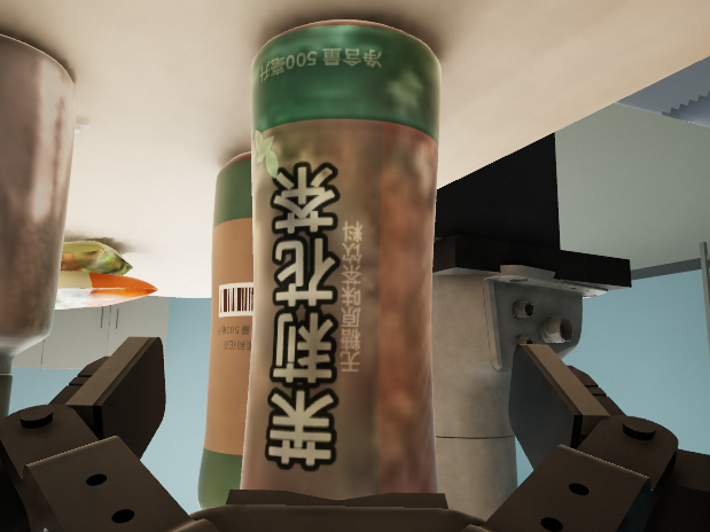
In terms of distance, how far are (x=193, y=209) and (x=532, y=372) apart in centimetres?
31.3

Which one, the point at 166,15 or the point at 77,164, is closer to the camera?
the point at 166,15

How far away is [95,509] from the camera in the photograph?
69mm

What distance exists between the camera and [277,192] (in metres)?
0.173

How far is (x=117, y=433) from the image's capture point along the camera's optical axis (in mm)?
114

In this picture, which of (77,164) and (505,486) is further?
(505,486)

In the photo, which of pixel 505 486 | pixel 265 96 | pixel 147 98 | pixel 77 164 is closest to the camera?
pixel 265 96

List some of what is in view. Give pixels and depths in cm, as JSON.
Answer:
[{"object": "orange snack packet", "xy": [108, 284], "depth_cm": 50.4}, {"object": "tea bottle", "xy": [335, 115], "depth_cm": 17.0}]

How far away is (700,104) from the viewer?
50.5cm

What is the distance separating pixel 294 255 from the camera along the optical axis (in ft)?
0.551

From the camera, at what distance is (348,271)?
16.5 centimetres

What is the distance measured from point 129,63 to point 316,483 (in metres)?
0.157

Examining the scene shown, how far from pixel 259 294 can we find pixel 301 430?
0.042 meters

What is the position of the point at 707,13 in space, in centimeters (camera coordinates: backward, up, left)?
(-17.9, 7.5, -10.5)

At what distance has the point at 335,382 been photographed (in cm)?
16.0

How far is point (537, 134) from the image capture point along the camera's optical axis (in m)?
0.269

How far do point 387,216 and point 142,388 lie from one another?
0.080 metres

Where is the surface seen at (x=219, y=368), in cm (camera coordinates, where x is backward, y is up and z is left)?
(-27.7, -4.8, 6.4)
